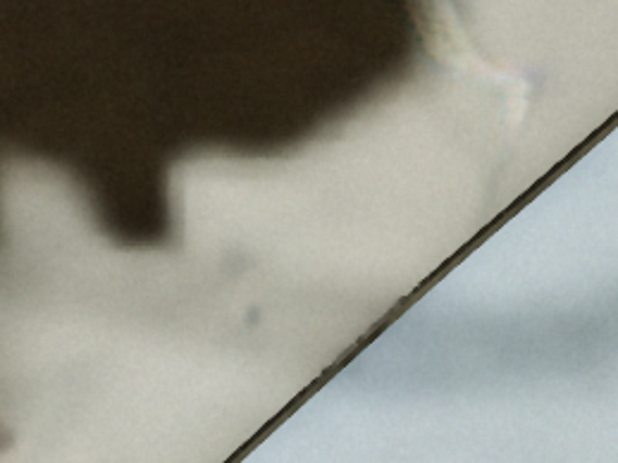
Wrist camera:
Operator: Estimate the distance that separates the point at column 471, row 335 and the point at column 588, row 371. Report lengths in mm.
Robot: approx 19mm
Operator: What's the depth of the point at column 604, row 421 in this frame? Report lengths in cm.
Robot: I'd say 26.7cm.
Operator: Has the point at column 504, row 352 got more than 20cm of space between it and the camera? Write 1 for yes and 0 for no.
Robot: 1
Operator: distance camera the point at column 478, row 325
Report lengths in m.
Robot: Approximately 0.260m.
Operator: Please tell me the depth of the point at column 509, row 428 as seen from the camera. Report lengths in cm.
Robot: Roughly 26.6cm.
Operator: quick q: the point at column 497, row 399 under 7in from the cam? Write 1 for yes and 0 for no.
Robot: 0
